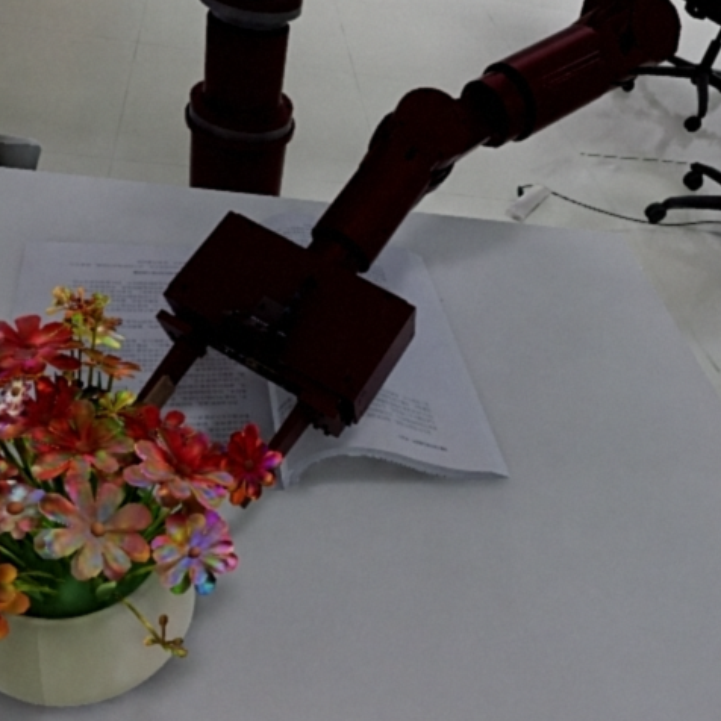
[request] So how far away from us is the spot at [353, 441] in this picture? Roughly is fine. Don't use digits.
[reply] Forty-eight centimetres.
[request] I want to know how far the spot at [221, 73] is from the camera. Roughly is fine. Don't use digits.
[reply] Eighty-nine centimetres.
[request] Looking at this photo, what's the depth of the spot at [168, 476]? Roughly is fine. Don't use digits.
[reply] Twenty-eight centimetres.
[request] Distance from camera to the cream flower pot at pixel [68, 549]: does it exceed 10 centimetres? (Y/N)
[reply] Y.
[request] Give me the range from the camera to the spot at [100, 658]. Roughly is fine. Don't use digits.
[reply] Thirty-five centimetres.
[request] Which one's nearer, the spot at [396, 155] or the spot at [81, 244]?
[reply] The spot at [396, 155].
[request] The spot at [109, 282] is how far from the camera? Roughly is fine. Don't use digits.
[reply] Sixty centimetres.
